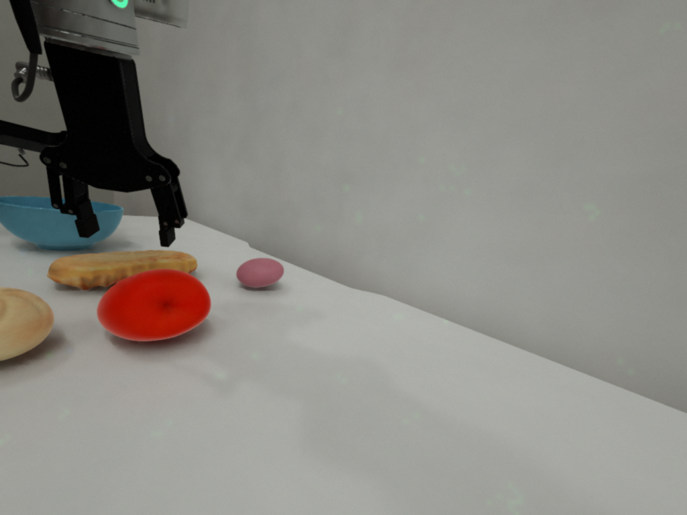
Estimate the true distance between point (544, 162) and the pink tomato at (267, 271). [inches] Round it. Write numbers in words.
Fifteen inches
Estimate the true distance between point (541, 25) and point (364, 501). [inches] Round it. Write numbers in words.
Twenty inches
Estimate the true distance between point (64, 79) and point (663, 451). [inches] Round it. Write numbers in words.
Twenty inches
Estimate the true distance between point (251, 222) and point (626, 436). [inches] Round it. Write numbers in words.
Twenty-nine inches
How far back from the lens is the pink tomato at (267, 271)? [inches] Round it. Write numbers in words.
Fifteen inches
What's the depth to point (663, 451)? [inches] Round it. Write numbers in words.
Eight inches
Which is nearer in depth, point (544, 162) or point (251, 222)?
Point (544, 162)
